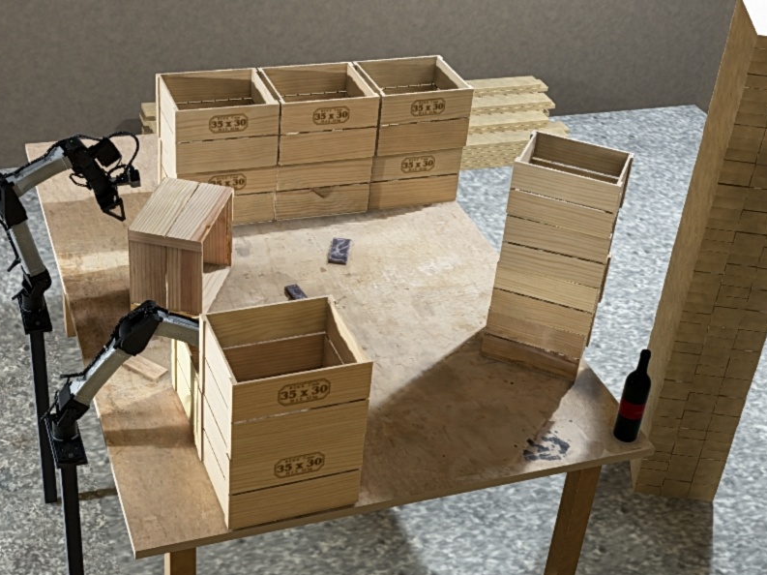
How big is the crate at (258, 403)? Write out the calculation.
Actual size ≈ 37.9 cm
Edges: (275, 303), (297, 448)
Size in pixels = √((297 - 275)² + (448 - 303)²) = 147 px
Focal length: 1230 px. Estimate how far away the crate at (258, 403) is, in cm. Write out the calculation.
Depth = focal length × actual size / size in pixels = 1230 × 37.9 / 147 = 317.1 cm
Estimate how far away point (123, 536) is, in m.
4.112
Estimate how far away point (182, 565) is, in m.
3.219
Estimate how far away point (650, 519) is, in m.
4.435
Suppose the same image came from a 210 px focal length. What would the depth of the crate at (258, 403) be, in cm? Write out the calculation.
Depth = focal length × actual size / size in pixels = 210 × 37.9 / 147 = 54.1 cm
